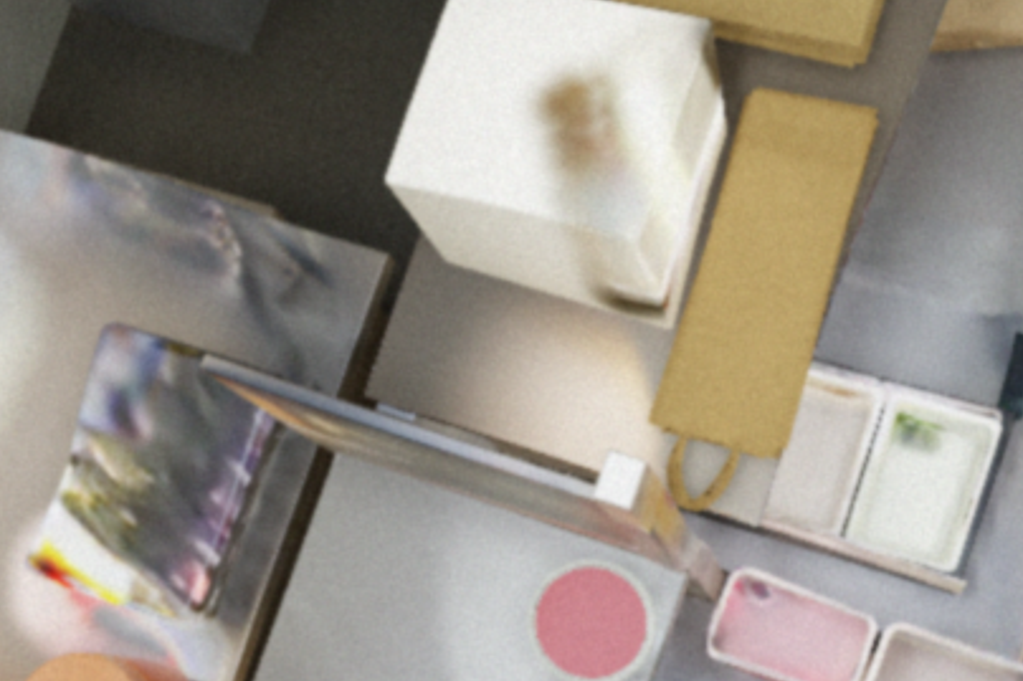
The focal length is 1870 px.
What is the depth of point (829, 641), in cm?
176.7
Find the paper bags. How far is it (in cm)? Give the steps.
Pixel: (755, 332)
Endpoints: (694, 282), (822, 321)
Span in the image = √((822 − 694)² + (321 − 282)²) = 134 px
Actual span ≈ 10.4 cm
Depth = focal length × actual span / span in the image = 1870 × 10.4 / 134 = 145.1 cm
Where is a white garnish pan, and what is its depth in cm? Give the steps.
Pixel: (907, 502)
Endpoints: (868, 463), (979, 499)
Span in the image = √((979 − 868)² + (499 − 463)²) = 117 px
Actual span ≈ 10.6 cm
Depth = focal length × actual span / span in the image = 1870 × 10.6 / 117 = 169.4 cm
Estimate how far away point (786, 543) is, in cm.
190.3
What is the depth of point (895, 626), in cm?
167.7
